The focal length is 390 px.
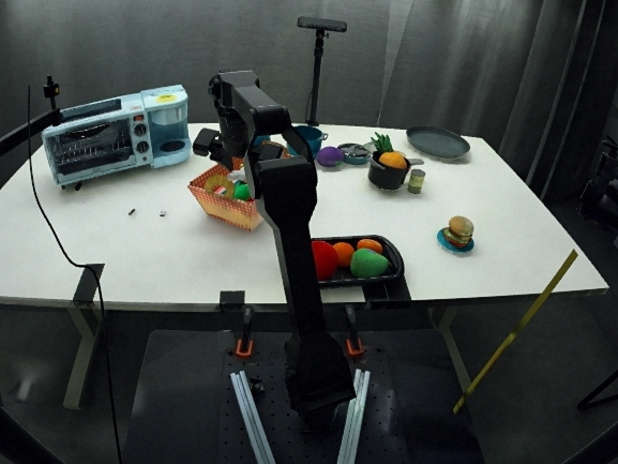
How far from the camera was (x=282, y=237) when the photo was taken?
0.474 meters

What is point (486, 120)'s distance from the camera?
6.880 ft

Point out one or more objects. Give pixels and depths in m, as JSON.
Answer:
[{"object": "light blue toaster oven", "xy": [136, 128], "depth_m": 1.016}, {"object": "dark grey oval dish", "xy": [425, 141], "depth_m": 1.419}, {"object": "black pot", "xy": [390, 175], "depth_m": 1.053}, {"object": "toy hamburger", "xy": [458, 226], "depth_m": 0.887}]

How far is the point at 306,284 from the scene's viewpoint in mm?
488

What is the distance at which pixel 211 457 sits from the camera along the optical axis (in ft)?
1.731

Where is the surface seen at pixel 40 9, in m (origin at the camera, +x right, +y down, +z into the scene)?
(-1.277, -1.060, 1.318)

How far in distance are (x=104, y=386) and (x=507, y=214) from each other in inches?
62.52

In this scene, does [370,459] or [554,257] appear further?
[554,257]

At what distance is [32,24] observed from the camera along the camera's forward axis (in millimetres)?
1353

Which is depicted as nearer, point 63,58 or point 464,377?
point 464,377

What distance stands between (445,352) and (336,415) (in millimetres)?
283

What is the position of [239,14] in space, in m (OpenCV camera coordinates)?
(-0.326, -0.992, 1.566)

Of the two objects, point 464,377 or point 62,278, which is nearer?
point 62,278

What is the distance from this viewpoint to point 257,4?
155.0 cm

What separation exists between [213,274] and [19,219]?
2.158 feet

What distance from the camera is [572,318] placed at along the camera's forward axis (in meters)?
1.734

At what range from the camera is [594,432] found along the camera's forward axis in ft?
3.924

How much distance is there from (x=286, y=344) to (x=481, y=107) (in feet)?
6.666
